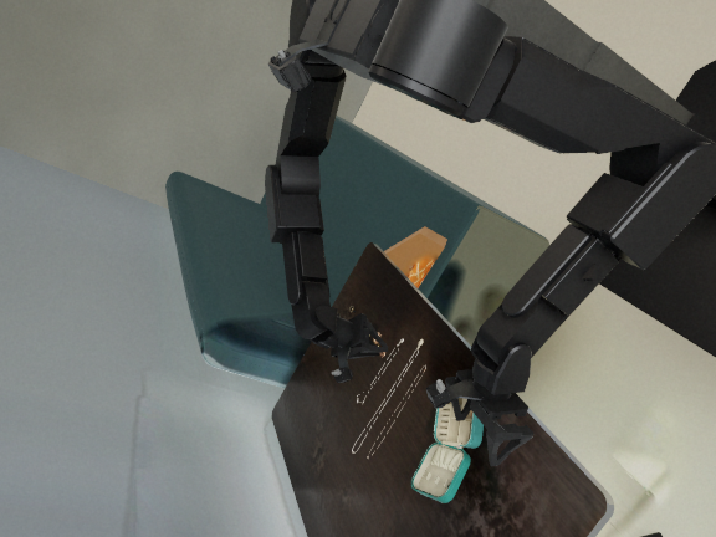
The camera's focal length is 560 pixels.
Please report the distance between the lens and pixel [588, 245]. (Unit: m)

0.76

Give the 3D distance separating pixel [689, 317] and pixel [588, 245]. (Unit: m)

0.62

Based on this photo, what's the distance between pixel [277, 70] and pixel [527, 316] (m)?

0.47

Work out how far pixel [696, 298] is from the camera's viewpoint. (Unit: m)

1.23

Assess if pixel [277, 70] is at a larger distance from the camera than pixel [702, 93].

no

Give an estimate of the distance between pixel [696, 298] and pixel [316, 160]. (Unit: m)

0.85

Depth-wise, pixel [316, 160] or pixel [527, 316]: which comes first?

pixel [527, 316]

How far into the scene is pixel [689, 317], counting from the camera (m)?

1.23

